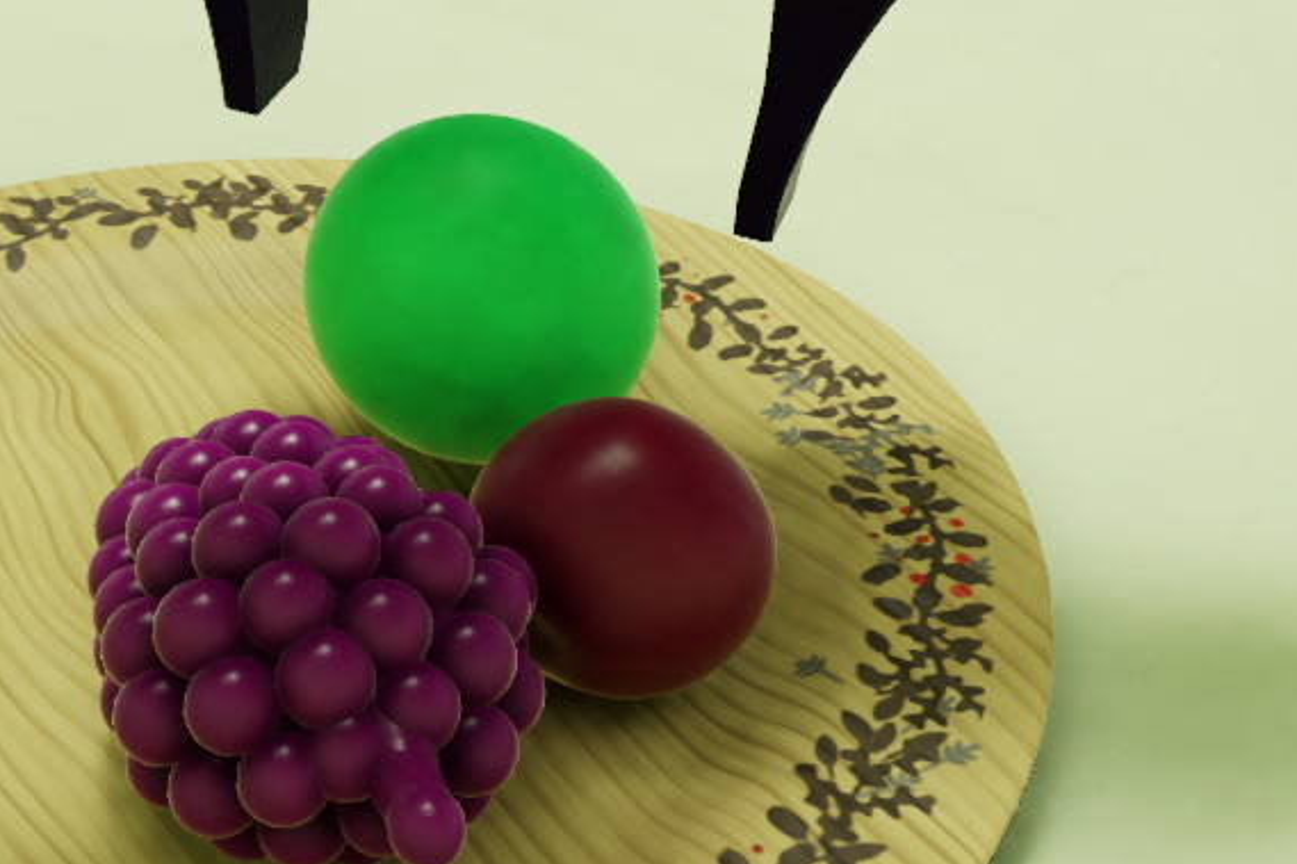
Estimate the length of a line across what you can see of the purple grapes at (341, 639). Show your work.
Physical size ≈ 6.8 cm
Opposite edges: (93, 636), (528, 643)
Apparent size = sqrt((528 - 93)^2 + (643 - 636)^2) = 435 px
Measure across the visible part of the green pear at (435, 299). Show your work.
Physical size ≈ 6.5 cm
Opposite edges: (319, 356), (635, 203)
Apparent size = sqrt((635 - 319)^2 + (356 - 203)^2) = 351 px
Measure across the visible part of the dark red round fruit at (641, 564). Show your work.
Physical size ≈ 5.0 cm
Opposite edges: (577, 401), (689, 685)
Apparent size = sqrt((689 - 577)^2 + (685 - 401)^2) = 305 px
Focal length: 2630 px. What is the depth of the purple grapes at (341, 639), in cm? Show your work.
Depth = focal length * physical size / apparent size = 2630 * 6.8 / 435 = 41.1 cm
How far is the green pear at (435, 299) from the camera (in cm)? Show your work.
Depth = focal length * physical size / apparent size = 2630 * 6.5 / 351 = 48.7 cm
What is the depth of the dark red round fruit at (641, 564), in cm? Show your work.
Depth = focal length * physical size / apparent size = 2630 * 5.0 / 305 = 43.1 cm
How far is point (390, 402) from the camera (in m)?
0.480
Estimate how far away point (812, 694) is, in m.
0.439
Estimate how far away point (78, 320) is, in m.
0.554
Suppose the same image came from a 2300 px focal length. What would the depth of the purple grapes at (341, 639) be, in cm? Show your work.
Depth = focal length * physical size / apparent size = 2300 * 6.8 / 435 = 36.0 cm
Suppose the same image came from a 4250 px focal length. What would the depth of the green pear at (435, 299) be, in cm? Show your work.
Depth = focal length * physical size / apparent size = 4250 * 6.5 / 351 = 78.7 cm
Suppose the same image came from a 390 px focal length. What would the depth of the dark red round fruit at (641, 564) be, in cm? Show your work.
Depth = focal length * physical size / apparent size = 390 * 5.0 / 305 = 6.4 cm
